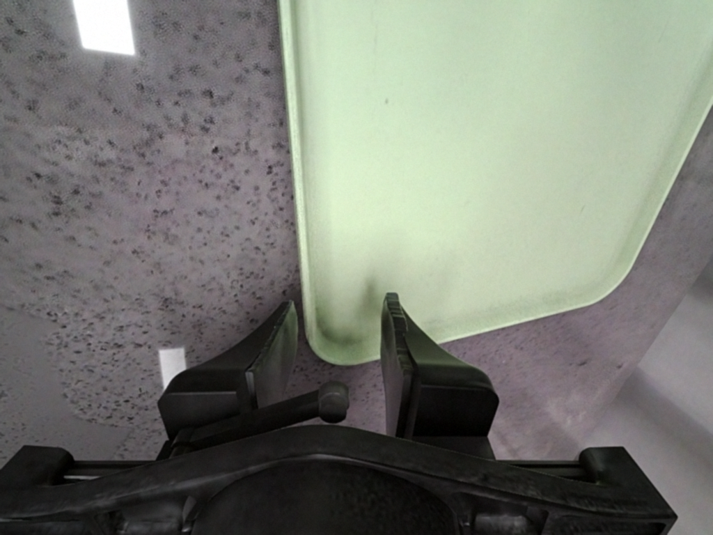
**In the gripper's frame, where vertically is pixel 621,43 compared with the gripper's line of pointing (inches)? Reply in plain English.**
I'd say 4.6 in up.

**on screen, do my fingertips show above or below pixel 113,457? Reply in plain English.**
In the image, the fingertips are above pixel 113,457.

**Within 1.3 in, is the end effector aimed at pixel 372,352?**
No

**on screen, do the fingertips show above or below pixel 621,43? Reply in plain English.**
In the photo, the fingertips are below pixel 621,43.

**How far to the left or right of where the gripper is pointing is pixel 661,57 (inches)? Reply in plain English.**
Estimate: 7.3 in right.

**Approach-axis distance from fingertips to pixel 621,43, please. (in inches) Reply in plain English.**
3.6 in ahead.

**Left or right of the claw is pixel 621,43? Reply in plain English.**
Right, I think.

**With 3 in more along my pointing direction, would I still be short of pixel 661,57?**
Yes

